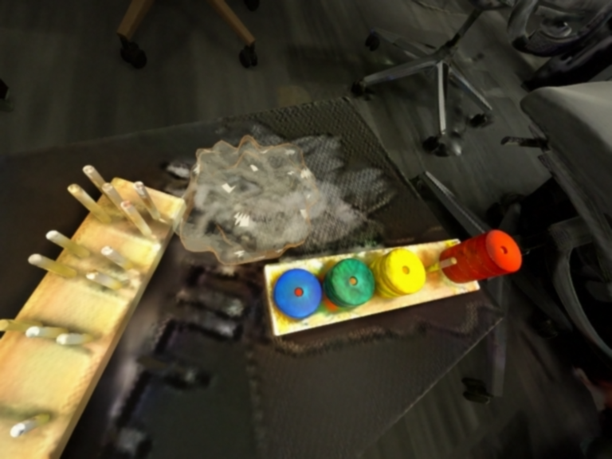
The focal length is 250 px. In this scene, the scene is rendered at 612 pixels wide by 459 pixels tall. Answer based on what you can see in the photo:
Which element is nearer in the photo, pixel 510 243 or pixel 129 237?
pixel 129 237

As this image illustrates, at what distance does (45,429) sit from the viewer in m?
0.134

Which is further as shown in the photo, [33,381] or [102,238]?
[102,238]

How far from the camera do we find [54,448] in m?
0.133

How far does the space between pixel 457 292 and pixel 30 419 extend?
0.997 feet

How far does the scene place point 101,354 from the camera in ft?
0.499

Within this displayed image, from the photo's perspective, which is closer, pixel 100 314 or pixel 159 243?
pixel 100 314

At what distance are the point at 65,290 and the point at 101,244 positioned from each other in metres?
0.034

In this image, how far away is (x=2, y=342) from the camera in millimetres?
142

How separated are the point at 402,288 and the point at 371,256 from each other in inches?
1.82

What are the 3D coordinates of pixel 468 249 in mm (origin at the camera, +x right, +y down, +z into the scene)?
(139, 17, 217)

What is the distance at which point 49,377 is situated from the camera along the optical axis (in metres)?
0.142

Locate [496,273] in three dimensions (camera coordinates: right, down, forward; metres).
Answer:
(0.156, 0.036, 0.208)

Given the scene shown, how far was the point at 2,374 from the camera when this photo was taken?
0.138m

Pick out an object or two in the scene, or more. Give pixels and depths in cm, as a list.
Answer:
- green disc [361,288]: 19.2 cm
- yellow disc [417,280]: 19.6 cm
- red disc [450,252]: 23.7 cm
- wooden pegboard [41,401]: 13.8 cm
- blue disc [286,291]: 18.6 cm

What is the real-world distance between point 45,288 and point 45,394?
0.196 ft

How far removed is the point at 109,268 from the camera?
170mm

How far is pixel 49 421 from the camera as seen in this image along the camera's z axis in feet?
0.446
